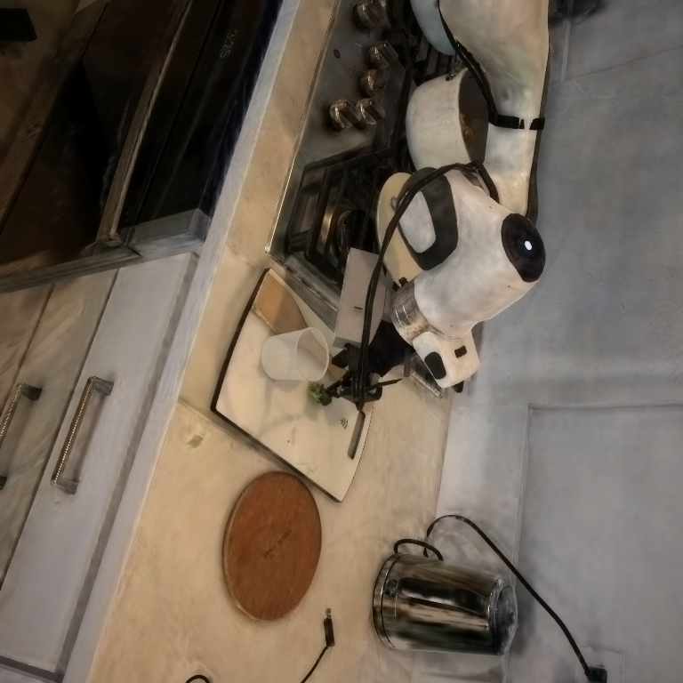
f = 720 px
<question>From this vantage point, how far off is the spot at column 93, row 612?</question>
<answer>About 74.2 cm</answer>
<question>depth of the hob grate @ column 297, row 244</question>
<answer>About 98.9 cm</answer>
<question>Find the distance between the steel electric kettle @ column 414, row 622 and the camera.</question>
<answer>About 106.1 cm</answer>
